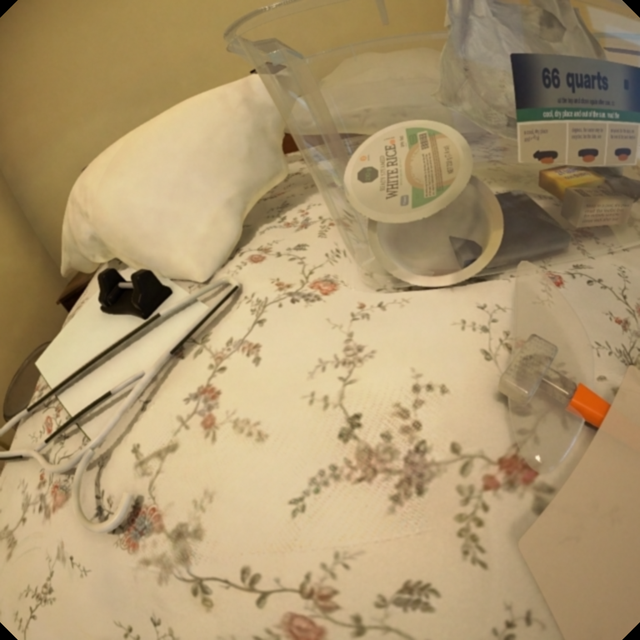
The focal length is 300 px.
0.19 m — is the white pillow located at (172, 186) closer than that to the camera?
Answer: Nope
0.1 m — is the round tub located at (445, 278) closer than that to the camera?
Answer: Nope
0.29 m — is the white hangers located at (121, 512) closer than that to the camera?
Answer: Yep
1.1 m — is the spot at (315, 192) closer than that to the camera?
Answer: Yep
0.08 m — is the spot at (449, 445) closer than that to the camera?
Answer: Nope
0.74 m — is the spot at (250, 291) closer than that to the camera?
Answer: Yep
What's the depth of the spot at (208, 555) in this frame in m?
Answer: 0.127 m from the camera.
